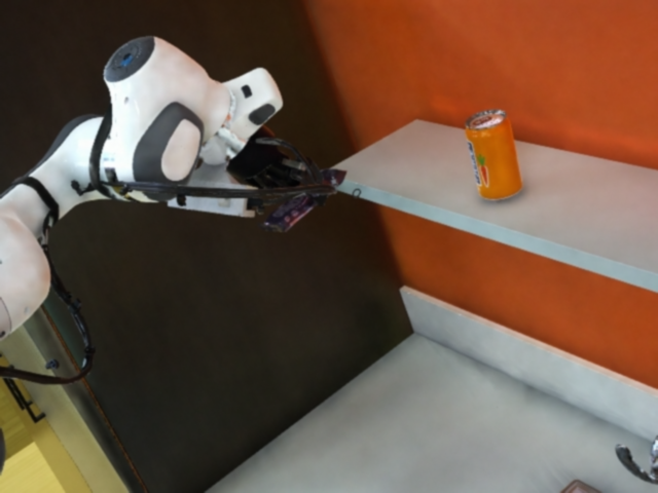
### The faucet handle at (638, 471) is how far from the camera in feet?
~4.8 ft

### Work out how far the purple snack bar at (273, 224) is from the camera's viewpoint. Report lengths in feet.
~4.5 ft

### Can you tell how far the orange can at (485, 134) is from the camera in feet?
~4.3 ft

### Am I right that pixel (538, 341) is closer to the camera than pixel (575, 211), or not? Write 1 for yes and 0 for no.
0

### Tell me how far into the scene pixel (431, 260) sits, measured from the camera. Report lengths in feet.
~6.2 ft

